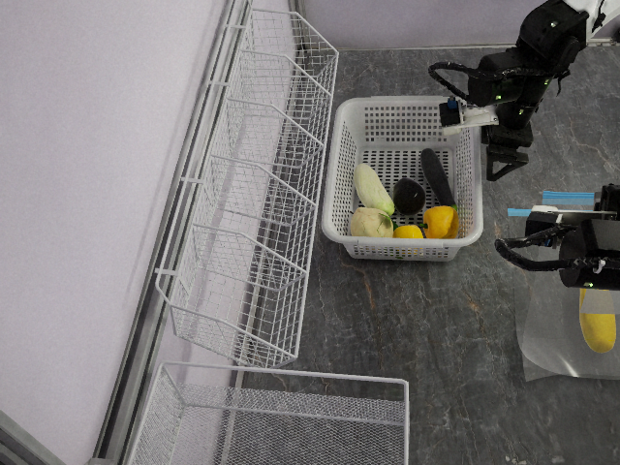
Estimate depth: the mesh basket at (166, 377).
0.699 metres.
How far off is the pale elongated vegetable at (366, 180) from whoever took this picture?
1.239 metres.
how far away is the white wire basket at (160, 272) from the camera in this shot
0.675 metres.
Checking: how far is the yellow fruit at (449, 225) from my camera right now?
1.142 metres.
Is the white plastic basket at (355, 112) further back in the scene than the spot at pixel (342, 341)? Yes or no?
Yes.
